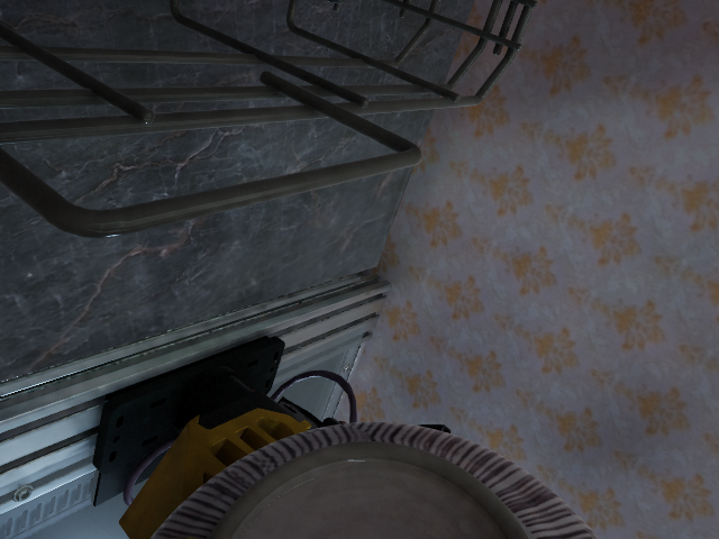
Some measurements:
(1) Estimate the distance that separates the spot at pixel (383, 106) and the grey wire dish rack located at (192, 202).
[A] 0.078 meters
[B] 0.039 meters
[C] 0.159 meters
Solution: [C]
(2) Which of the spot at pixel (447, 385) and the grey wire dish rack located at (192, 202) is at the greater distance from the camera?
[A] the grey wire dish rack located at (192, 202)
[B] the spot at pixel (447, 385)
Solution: [B]
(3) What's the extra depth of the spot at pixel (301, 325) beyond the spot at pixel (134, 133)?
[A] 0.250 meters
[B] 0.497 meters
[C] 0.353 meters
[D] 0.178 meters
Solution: [B]
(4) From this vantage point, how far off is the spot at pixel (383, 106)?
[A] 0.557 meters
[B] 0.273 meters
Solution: [B]
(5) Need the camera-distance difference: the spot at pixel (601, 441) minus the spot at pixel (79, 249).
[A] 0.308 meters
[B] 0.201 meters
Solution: [A]
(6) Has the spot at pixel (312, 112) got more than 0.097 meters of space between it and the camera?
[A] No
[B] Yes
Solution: [B]
